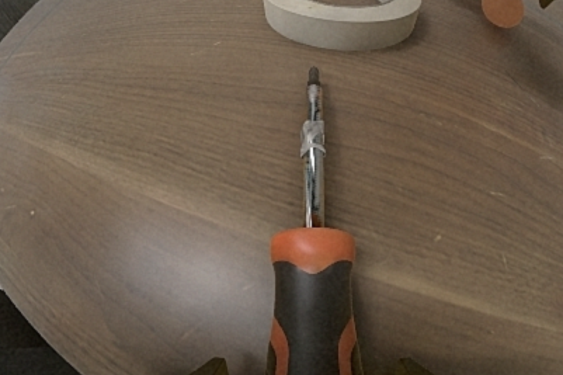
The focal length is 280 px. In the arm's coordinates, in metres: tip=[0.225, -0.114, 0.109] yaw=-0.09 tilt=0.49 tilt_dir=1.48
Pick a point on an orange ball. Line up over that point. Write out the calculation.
Orange ball: pixel (504, 7)
Where the gripper would land: (312, 364)
Gap right in the picture ≈ 0.161 m
Gap up in the picture ≈ 0.238 m
Picture right, in the arm's axes = (cos(yaw), sin(yaw)) = (cos(-0.09), sin(-0.09)) = (0.996, -0.090)
Picture up, in the arm's axes = (-sin(yaw), cos(yaw)) = (0.090, 0.996)
Move = gap right × picture right + gap up × picture up = 0.161 × (0.996, -0.090) + 0.238 × (0.090, 0.996) = (0.182, 0.223) m
Target = tip + move = (0.225, -0.114) + (0.182, 0.223) = (0.407, 0.109) m
Distance to move = √(0.182² + 0.223²) = 0.288 m
Lined up to begin with (within 0.02 m)? 0.288 ≥ 0.02, so no
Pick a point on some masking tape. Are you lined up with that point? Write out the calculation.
Masking tape: pixel (405, 2)
Where the gripper would land: (312, 364)
Gap right in the picture ≈ 0.064 m
Gap up in the picture ≈ 0.209 m
Picture right, in the arm's axes = (cos(yaw), sin(yaw)) = (cos(-0.09), sin(-0.09)) = (0.996, -0.090)
Picture up, in the arm's axes = (-sin(yaw), cos(yaw)) = (0.090, 0.996)
Move = gap right × picture right + gap up × picture up = 0.064 × (0.996, -0.090) + 0.209 × (0.090, 0.996) = (0.083, 0.202) m
Target = tip + move = (0.225, -0.114) + (0.083, 0.202) = (0.308, 0.088) m
Distance to move = √(0.083² + 0.202²) = 0.218 m
Lined up (within 0.02 m)? 0.218 ≥ 0.02, so no
